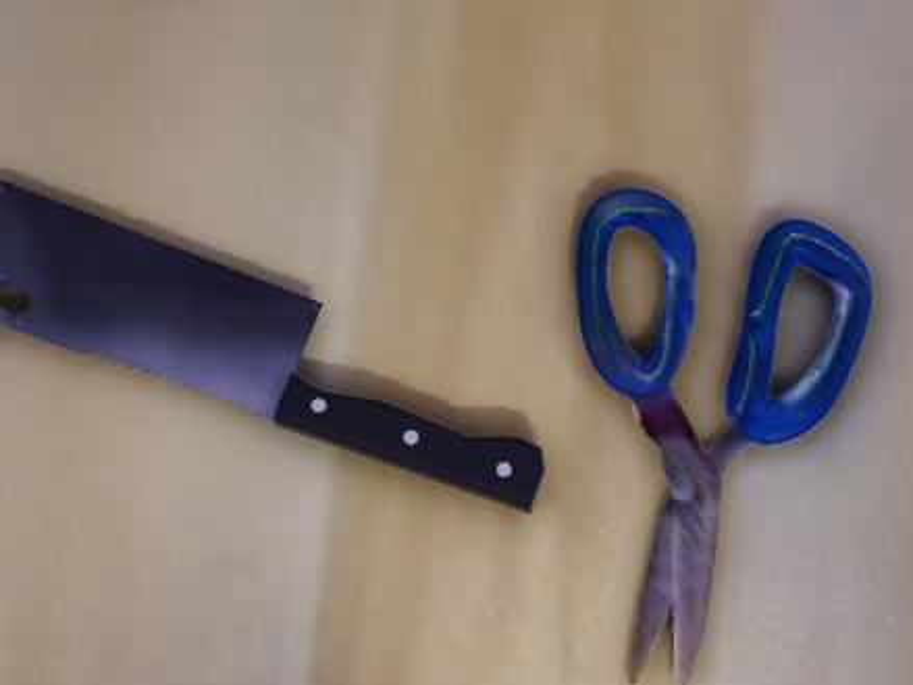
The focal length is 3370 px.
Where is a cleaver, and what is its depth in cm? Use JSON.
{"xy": [127, 296], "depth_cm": 124.9}
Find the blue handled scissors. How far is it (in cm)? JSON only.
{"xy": [666, 573], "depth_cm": 122.8}
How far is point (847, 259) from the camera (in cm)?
126.3
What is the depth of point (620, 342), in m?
1.250
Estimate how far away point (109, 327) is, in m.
1.244
